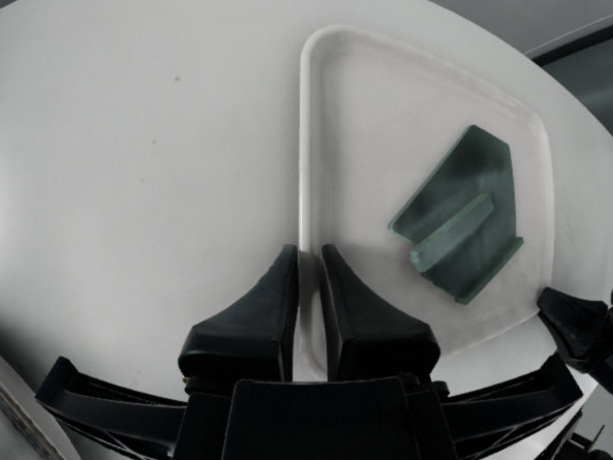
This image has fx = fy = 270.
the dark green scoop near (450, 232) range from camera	13 centimeters
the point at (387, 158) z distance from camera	14 centimeters
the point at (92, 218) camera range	11 centimeters
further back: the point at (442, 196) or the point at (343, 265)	The point at (442, 196)
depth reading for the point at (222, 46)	12 centimeters
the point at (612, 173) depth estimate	31 centimeters
